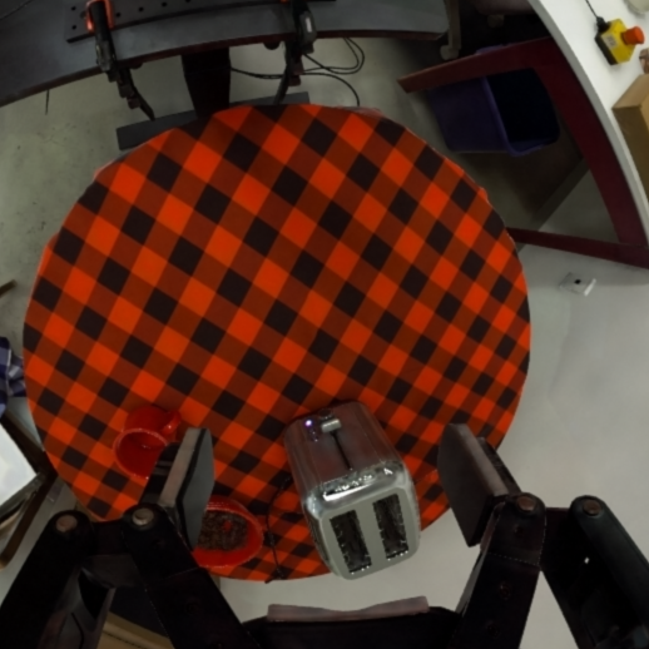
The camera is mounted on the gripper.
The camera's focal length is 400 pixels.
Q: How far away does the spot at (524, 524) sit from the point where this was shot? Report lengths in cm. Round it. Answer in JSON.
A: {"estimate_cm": 8}
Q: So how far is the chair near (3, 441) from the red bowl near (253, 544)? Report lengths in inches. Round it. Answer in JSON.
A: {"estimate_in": 24}
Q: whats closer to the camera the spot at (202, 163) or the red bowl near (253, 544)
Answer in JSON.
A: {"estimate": "spot at (202, 163)"}
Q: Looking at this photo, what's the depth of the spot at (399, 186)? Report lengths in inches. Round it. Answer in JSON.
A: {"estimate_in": 22}
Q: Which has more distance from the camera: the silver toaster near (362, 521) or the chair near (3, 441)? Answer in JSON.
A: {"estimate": "chair"}
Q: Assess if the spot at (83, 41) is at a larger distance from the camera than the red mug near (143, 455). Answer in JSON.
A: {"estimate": false}
